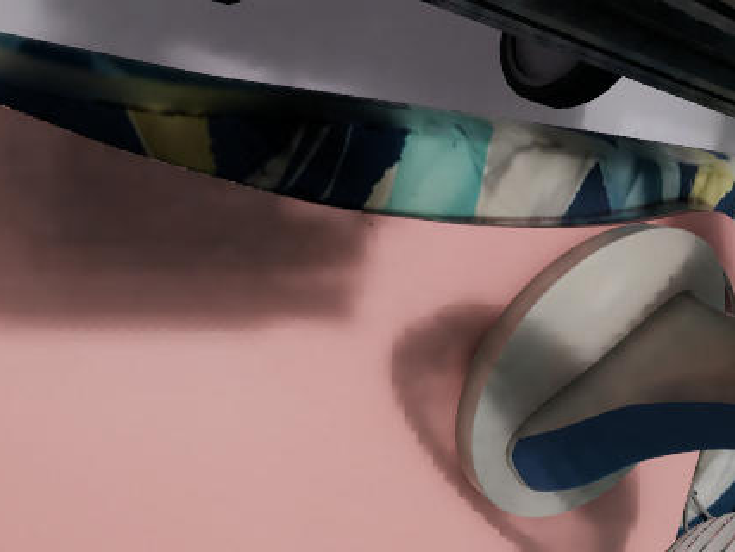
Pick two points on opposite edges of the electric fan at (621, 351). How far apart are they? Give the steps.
Actual size ≈ 13.9 cm
Edges: (598, 234), (643, 460)
Apparent size = √((643 - 598)² + (460 - 234)²) = 230 px
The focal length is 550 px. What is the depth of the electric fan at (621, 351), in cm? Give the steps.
Depth = focal length · actual size / apparent size = 550 · 13.9 / 230 = 33.2 cm
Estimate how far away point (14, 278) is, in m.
0.23
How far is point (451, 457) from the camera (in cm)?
35.3
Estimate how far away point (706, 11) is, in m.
0.24
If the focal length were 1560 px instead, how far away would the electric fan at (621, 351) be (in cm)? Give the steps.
Depth = focal length · actual size / apparent size = 1560 · 13.9 / 230 = 94.3 cm
